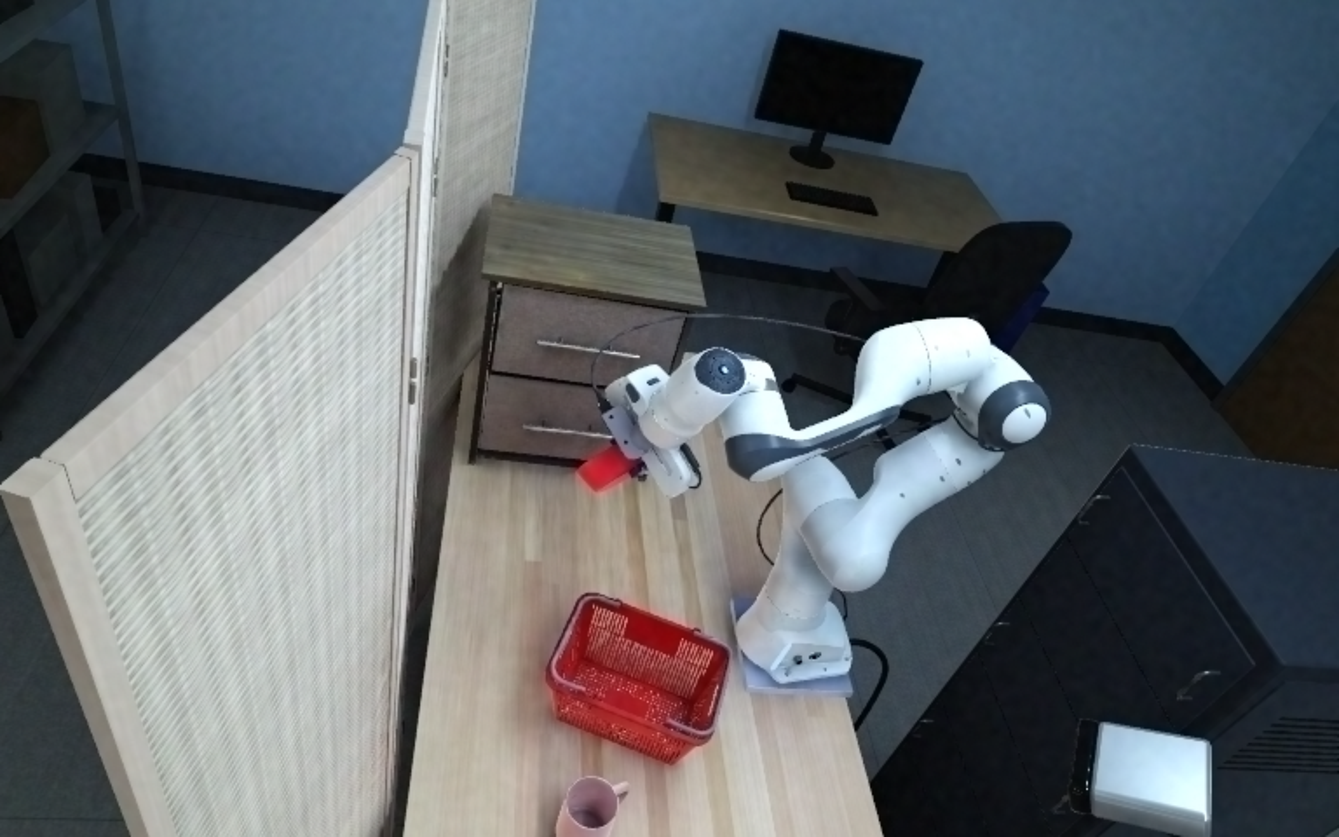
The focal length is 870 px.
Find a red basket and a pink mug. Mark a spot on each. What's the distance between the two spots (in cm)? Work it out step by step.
Red basket: pixel (645, 623), depth ~ 149.0 cm
Pink mug: pixel (581, 816), depth ~ 134.2 cm
Difference across the image ~ 28.0 cm
Depth difference = 149.0 - 134.2 = 14.8 cm
Total distance = sqrt(difference across the image**2 + depth difference**2) = sqrt(28.0**2 + 14.8**2) = 31.7 cm
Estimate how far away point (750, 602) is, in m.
1.718
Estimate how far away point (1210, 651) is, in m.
1.123
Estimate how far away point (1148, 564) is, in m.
1.244
